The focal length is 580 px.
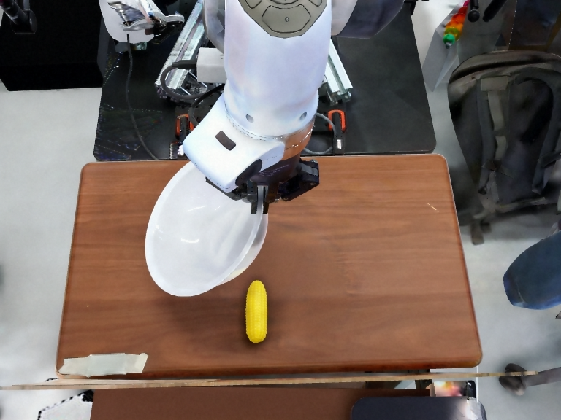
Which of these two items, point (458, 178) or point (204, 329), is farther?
point (458, 178)

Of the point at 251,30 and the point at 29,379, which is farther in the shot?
the point at 29,379

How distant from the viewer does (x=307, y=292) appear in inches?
33.78

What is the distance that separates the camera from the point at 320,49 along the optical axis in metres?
0.445

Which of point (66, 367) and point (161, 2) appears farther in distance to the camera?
point (161, 2)

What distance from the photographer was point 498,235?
5.725 feet

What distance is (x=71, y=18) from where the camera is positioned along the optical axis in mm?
1937

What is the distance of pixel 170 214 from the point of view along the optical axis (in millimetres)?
848

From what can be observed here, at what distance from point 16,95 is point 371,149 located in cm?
142.9

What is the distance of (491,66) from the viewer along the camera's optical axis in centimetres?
151.8

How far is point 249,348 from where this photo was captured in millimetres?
821

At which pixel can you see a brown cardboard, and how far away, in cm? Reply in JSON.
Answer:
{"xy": [60, 385], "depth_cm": 65.4}

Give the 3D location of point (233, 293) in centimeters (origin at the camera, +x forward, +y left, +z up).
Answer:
(85.6, 6.9, -12.3)

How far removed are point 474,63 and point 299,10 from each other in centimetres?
122.6

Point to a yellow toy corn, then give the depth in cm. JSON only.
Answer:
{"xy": [254, 316], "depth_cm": 81.2}

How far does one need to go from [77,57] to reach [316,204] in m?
1.272

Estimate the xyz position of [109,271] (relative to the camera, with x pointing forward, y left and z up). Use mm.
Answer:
(870, 254, -92)

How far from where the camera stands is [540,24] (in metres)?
1.626

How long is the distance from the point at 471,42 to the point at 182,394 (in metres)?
1.359
